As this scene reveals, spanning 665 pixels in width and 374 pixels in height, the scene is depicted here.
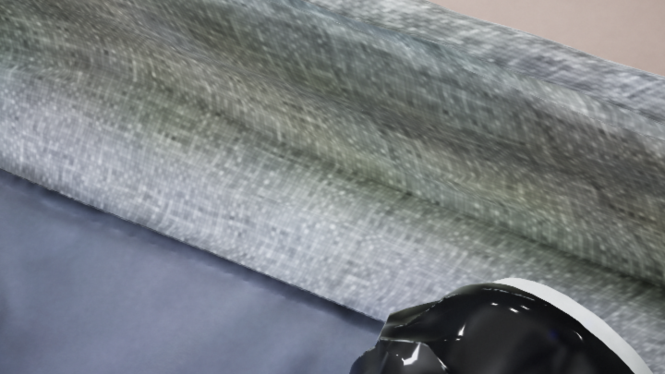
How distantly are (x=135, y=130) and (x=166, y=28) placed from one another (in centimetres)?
3.7

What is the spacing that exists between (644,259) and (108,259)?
5.20 inches

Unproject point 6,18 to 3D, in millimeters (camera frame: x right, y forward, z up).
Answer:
(-81, 490, 42)

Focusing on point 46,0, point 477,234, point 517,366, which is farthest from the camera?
point 46,0

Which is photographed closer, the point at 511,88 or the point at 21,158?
the point at 511,88

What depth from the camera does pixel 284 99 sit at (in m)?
0.44

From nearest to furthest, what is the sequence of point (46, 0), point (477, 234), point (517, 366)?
point (517, 366)
point (477, 234)
point (46, 0)

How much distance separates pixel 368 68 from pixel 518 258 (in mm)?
54

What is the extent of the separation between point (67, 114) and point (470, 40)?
0.483 feet

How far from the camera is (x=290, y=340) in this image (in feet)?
1.43

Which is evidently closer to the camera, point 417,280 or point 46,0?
point 417,280

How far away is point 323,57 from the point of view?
406mm

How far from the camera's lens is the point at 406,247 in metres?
0.43

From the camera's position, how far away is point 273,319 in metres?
0.44

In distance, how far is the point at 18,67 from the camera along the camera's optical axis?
48.9 cm

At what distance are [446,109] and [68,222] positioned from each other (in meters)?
0.12

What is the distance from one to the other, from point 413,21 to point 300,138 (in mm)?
87

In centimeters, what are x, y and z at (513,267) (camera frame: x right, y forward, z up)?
(3.8, 41.7, -1.7)

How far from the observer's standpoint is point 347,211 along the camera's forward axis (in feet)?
1.44

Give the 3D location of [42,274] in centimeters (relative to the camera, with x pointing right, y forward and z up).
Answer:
(-6.9, 46.8, -2.1)

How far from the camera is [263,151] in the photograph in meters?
0.45

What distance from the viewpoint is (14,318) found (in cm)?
46.1

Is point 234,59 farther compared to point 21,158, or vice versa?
point 21,158
